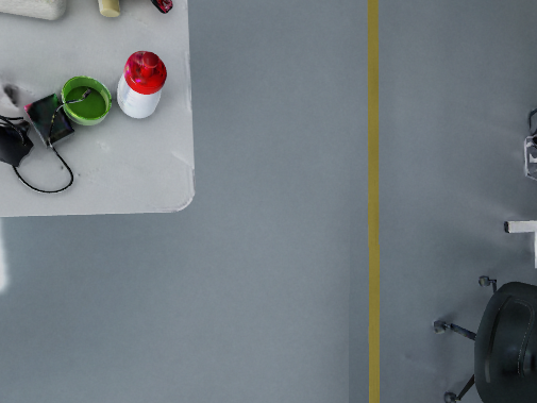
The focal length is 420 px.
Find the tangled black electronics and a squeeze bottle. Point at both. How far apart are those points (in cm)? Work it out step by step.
Tangled black electronics: pixel (5, 139), depth: about 53.9 cm
Squeeze bottle: pixel (146, 82), depth: about 50.1 cm
Offset across the image: about 20.3 cm
Depth offset = 53.9 - 50.1 = 3.8 cm
Total distance = sqrt(offset across the image^2 + depth offset^2) = sqrt(20.3^2 + 3.8^2) = 20.7 cm
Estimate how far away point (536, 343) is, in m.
1.219
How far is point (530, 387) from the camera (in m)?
1.214
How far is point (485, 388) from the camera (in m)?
1.360
